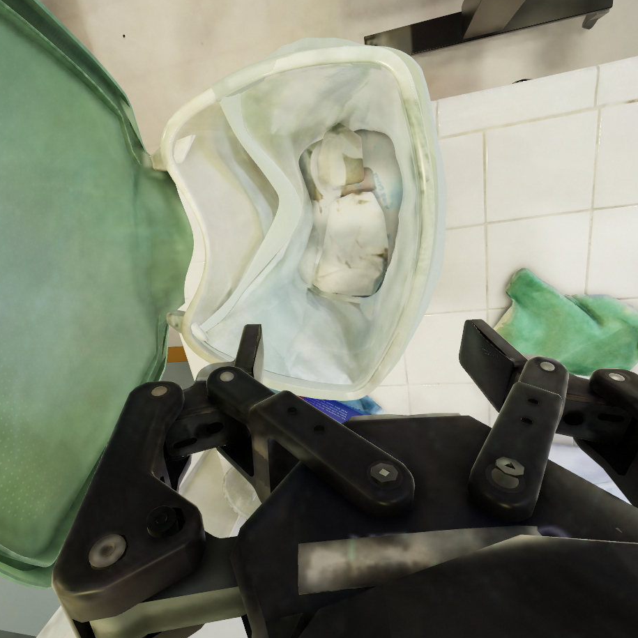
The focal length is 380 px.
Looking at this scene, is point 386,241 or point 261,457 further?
point 386,241

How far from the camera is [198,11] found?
1230mm

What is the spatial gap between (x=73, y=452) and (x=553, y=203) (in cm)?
51.5

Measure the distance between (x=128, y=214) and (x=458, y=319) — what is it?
413mm

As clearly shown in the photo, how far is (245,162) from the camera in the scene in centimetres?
36.3

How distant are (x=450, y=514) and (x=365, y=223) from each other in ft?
1.13

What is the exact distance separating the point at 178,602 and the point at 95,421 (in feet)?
0.73

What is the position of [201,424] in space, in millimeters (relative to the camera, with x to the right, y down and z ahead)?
(-33, 30, 108)

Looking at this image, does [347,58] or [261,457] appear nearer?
[261,457]

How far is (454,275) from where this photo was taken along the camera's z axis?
1.615ft

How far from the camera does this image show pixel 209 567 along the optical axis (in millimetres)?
71

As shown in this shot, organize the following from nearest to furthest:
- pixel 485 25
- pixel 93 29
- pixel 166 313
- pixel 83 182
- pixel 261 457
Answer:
pixel 261 457
pixel 83 182
pixel 166 313
pixel 485 25
pixel 93 29

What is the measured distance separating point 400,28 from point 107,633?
1.33m

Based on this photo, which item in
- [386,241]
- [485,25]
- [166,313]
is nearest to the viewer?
[166,313]

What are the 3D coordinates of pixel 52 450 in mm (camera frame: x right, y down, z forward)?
(-151, 75, 214)

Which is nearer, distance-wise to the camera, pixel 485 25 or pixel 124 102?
pixel 124 102

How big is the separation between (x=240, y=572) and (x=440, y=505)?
0.04m

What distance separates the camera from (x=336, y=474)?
0.251ft

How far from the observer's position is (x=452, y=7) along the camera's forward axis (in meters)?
1.10

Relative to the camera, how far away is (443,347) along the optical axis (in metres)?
0.53

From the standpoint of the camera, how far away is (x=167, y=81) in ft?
4.37

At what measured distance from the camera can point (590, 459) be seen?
0.53 m

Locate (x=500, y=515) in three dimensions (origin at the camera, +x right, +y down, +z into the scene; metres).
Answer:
(0.034, 0.036, 0.071)
